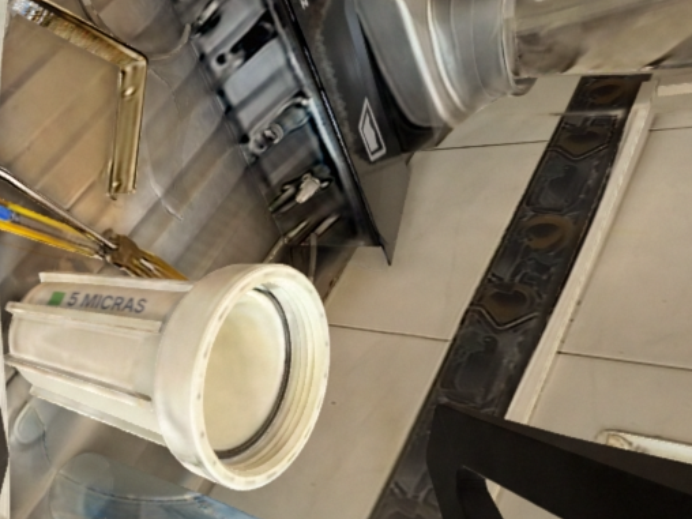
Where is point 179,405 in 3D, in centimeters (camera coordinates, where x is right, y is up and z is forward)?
(-7.6, -6.4, 24.6)

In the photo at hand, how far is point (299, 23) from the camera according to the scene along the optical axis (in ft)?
1.437

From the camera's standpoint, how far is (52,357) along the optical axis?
315mm

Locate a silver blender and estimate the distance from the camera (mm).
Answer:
(435,79), 589 mm

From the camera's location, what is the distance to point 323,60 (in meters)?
0.471

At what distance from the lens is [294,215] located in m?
0.575

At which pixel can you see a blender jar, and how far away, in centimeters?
(590, 2), 52.9 centimeters

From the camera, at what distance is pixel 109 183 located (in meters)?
0.414

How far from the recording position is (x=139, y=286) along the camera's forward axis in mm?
315

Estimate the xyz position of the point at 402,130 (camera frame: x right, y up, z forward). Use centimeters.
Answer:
(3.6, 11.4, 62.8)

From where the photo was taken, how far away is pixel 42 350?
0.320 metres

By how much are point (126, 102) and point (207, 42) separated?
0.092 meters

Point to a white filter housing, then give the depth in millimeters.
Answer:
[221, 352], 356 millimeters

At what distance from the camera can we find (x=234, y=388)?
0.345 m
